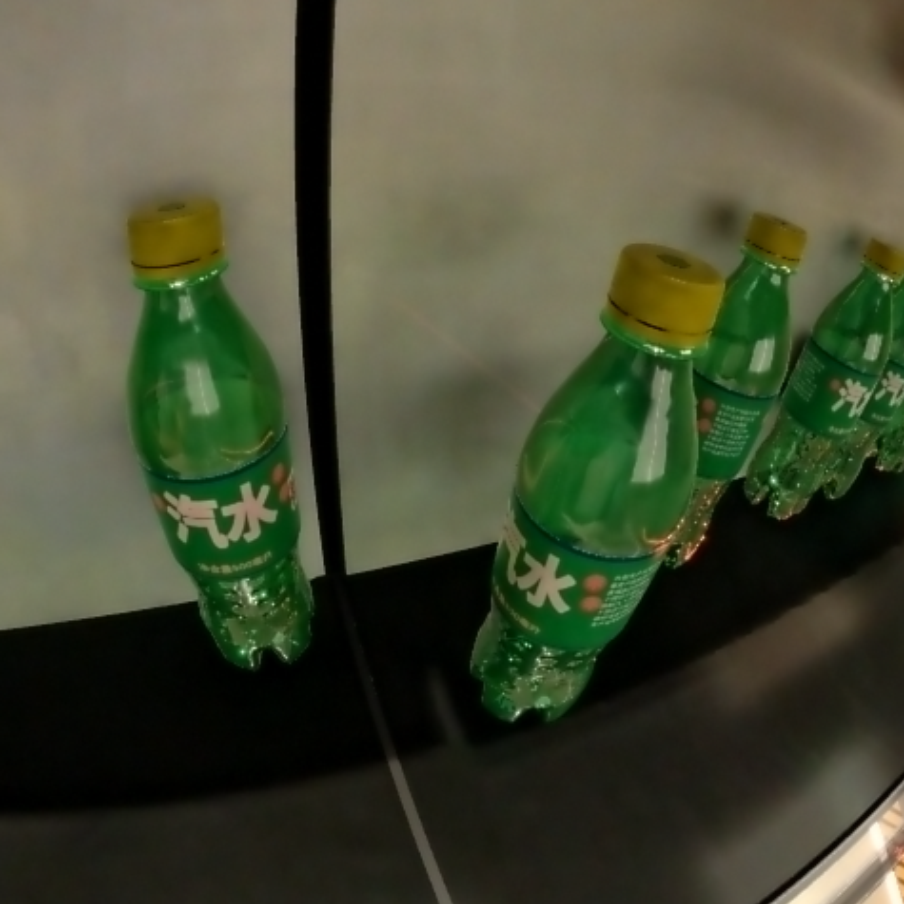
Is the green bottle at x=594, y=530 more than 10 cm wide, edge to edge? Return a boolean.
false
Estimate the camera's range to the green bottle at x=594, y=530. Reply in plain English.
That's 15.9 cm.
